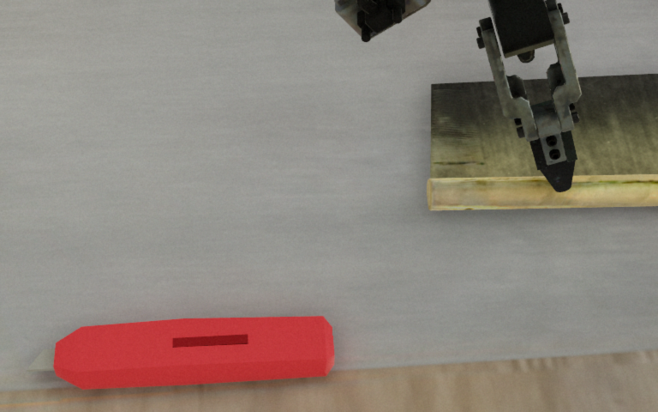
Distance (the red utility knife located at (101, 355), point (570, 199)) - 25.5 cm
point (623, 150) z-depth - 61.7 cm
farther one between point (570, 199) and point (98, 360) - Point (570, 199)
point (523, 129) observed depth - 51.9 cm
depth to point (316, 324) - 53.0 cm
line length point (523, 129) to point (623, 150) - 12.1 cm
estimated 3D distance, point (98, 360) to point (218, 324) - 5.8 cm
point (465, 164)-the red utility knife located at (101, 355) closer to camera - The red utility knife located at (101, 355)
